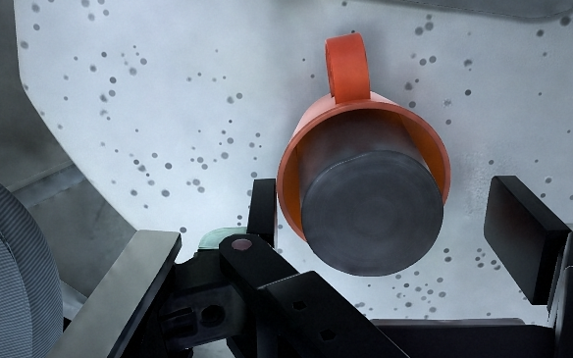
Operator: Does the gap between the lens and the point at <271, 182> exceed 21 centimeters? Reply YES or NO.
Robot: NO.
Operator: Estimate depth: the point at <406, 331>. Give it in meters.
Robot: Around 0.095 meters.
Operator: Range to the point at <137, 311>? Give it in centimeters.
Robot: Around 9.2 centimeters.
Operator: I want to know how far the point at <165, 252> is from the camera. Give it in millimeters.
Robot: Around 108 millimeters.
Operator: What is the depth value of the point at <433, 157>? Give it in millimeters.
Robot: Around 184 millimeters.
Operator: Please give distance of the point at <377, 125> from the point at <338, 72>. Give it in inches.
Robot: Around 0.8 inches.
